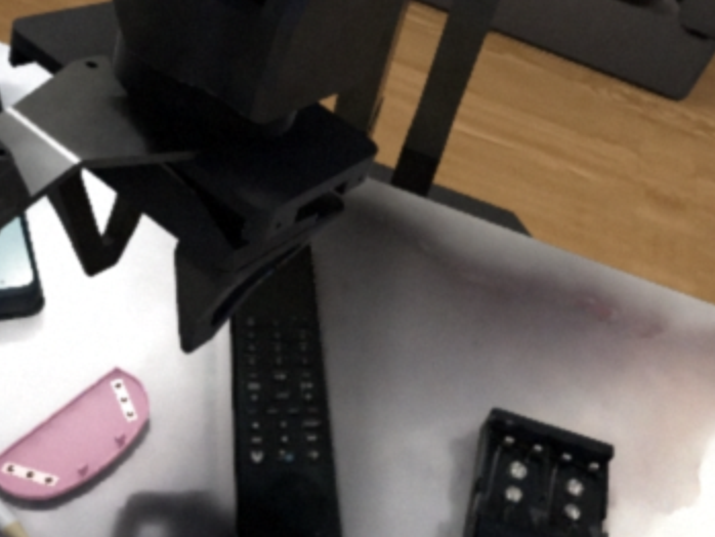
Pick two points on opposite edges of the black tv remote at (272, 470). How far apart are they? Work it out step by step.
Actual size ≈ 4.4 cm
Endpoints: (234, 474), (333, 464)
Size in the image = √((333 − 234)² + (474 − 464)²) = 100 px
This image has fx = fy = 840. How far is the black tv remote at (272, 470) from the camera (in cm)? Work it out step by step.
Depth = focal length × actual size / size in the image = 840 × 4.4 / 100 = 37.0 cm
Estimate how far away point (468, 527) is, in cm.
39.2
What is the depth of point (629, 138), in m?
2.21
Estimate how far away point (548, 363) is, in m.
0.48
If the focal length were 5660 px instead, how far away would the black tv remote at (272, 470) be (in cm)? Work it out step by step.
Depth = focal length × actual size / size in the image = 5660 × 4.4 / 100 = 249.0 cm
